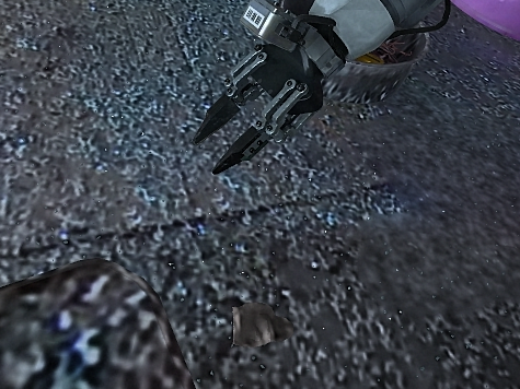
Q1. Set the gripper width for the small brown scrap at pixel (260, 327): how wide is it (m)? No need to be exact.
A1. 0.04m.

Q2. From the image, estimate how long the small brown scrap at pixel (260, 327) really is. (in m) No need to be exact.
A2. 0.06m.

